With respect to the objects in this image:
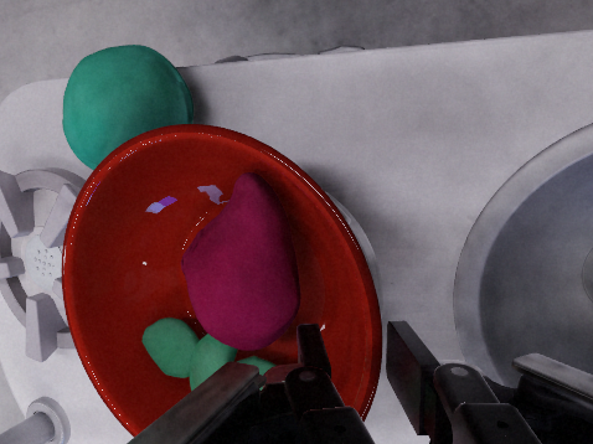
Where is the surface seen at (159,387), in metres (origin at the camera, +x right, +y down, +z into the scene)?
(-0.072, 0.087, 0.241)

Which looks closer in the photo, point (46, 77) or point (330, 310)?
point (330, 310)

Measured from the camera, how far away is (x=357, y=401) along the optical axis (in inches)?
6.80

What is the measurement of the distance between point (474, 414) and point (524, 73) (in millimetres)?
159

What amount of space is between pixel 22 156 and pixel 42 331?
12.7cm

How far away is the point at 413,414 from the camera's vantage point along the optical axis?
0.140 m

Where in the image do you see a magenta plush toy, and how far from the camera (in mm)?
[245, 235], 195 mm

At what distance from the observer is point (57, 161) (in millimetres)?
323

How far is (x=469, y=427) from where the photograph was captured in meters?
0.096

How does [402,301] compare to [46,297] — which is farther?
[46,297]

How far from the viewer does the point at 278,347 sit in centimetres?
24.2

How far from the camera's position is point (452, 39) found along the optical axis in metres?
0.616

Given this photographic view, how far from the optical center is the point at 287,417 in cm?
11.4

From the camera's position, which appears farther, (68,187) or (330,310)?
(68,187)

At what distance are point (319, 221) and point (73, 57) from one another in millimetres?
841

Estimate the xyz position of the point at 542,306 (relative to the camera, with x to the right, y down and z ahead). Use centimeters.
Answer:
(13.1, 4.6, 26.3)

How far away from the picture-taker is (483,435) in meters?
0.091

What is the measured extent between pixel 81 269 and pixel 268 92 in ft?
0.431
